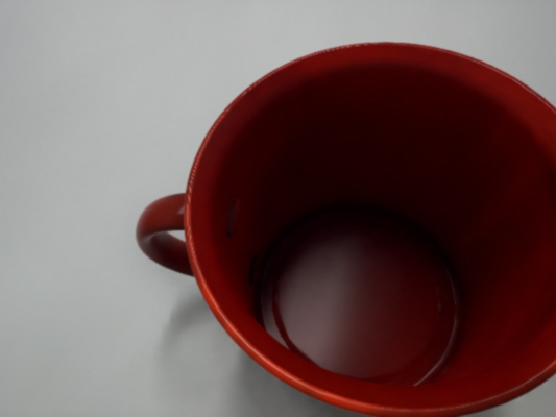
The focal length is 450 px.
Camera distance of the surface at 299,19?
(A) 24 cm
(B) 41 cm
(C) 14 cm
A
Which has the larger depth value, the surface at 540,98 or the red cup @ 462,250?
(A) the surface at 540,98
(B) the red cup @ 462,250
B
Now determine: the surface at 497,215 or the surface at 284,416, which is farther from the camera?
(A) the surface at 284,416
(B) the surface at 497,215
A
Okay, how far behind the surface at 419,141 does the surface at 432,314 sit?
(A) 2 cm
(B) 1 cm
A
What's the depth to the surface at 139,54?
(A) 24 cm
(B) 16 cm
A
